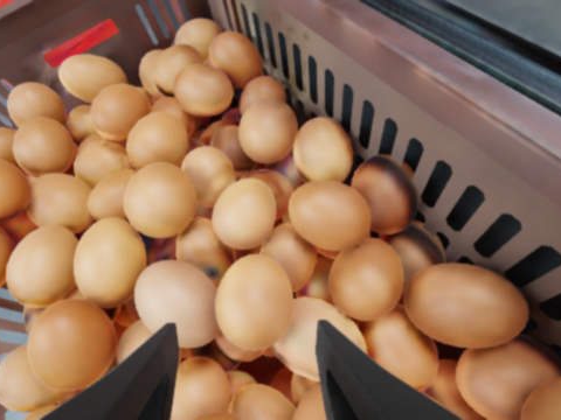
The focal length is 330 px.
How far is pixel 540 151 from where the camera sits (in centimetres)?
12.3

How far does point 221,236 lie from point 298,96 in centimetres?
14.0

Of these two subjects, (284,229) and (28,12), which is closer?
(284,229)

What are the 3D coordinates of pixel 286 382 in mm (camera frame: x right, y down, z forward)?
(4, 123, 238)

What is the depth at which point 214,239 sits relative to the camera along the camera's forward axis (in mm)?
202

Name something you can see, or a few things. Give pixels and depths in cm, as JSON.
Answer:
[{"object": "plastic basket", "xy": [523, 141], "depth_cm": 12.7}, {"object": "brown egg", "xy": [262, 298], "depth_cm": 15.4}]

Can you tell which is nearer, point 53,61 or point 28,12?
point 28,12

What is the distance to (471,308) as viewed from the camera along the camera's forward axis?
0.520 ft

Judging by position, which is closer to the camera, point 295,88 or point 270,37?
point 295,88

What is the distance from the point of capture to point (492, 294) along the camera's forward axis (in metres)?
0.159

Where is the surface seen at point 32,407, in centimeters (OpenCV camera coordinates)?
(-14.2, 11.3, 17.7)

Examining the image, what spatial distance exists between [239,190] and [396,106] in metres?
0.093

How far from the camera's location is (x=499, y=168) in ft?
0.466

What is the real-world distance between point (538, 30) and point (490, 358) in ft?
0.472

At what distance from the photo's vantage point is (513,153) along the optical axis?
133mm

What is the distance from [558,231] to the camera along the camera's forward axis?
135mm

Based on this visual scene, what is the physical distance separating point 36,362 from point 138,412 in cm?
12.5

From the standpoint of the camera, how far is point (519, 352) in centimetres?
16.6
